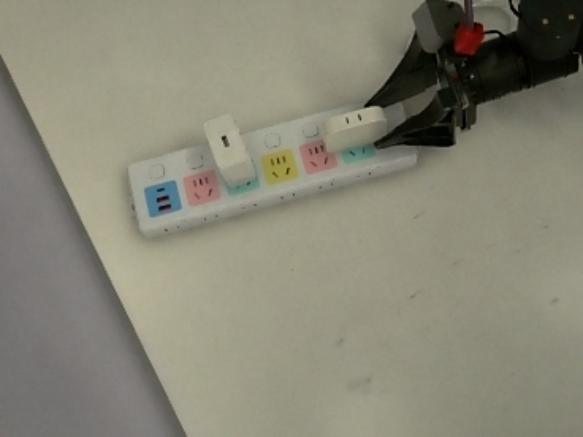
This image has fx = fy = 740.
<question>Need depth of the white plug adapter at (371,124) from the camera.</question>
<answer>The white plug adapter at (371,124) sits 73.0 cm from the camera.</answer>
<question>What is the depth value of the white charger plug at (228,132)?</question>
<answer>The white charger plug at (228,132) lies at roughly 73.8 cm from the camera.</answer>
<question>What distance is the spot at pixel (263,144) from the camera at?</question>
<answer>The estimated depth of the spot at pixel (263,144) from the camera is 79.1 cm.</answer>
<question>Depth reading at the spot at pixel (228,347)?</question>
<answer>The spot at pixel (228,347) is at a depth of 76.4 cm.</answer>
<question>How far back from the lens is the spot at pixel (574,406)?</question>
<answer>Looking through the camera, the spot at pixel (574,406) is about 71.0 cm away.</answer>
